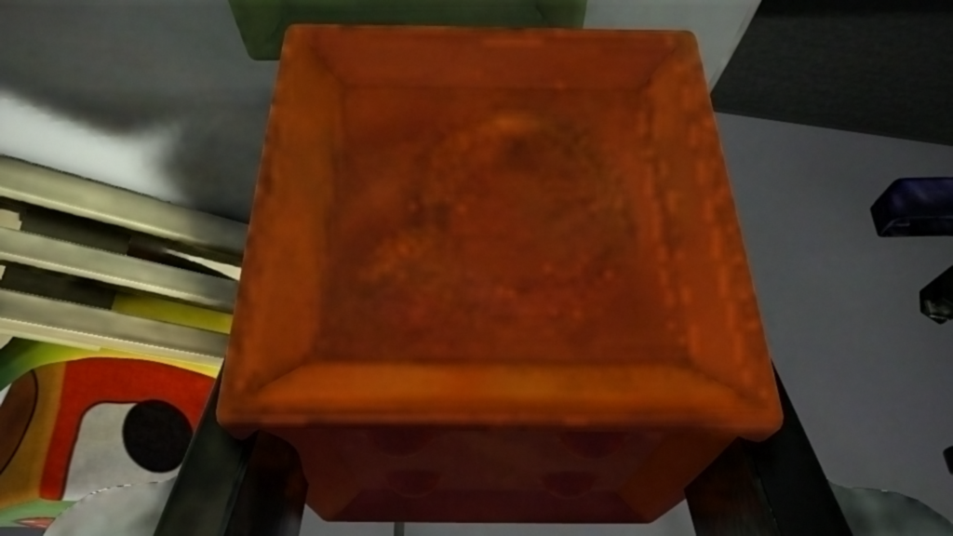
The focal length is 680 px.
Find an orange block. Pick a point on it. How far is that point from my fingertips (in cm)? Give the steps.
Where the fingertips would meet: at (491, 328), depth ≈ 9.5 cm
Orange block: at (505, 364), depth ≈ 7.1 cm
Forward = object depth - fingertip depth = 7.1 - 9.5 = -2.4 cm
Right of the fingertips ≈ 0.1 cm
Down from the fingertips ≈ 0.2 cm
Total distance = √(forward² + right² + down²) = √((-2.4)² + 0.1² + 0.2²) = 2.4 cm
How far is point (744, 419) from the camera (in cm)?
6.5
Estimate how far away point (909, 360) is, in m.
1.10
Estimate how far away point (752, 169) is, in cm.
123.2
